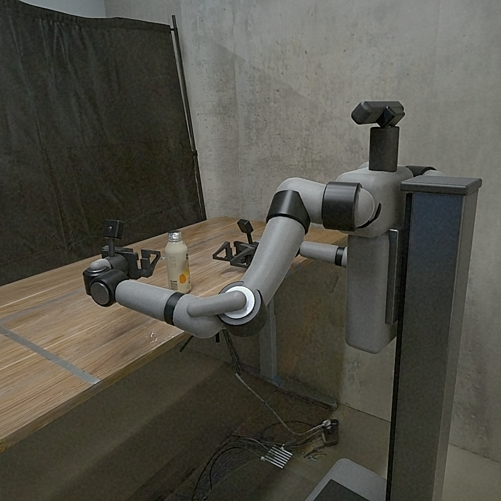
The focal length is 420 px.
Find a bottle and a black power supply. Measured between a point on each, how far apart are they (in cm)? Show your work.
Bottle: at (179, 262), depth ≈ 121.2 cm
Black power supply: at (329, 429), depth ≈ 187.9 cm
Gap in the image plane ≈ 93.9 cm
Depth gap = 187.9 − 121.2 = 66.7 cm
Distance = √(gap in the image plane² + depth gap²) = √(93.9² + 66.7²) = 115.2 cm
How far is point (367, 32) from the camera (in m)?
1.578
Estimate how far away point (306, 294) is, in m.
2.031
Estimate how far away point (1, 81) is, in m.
1.310
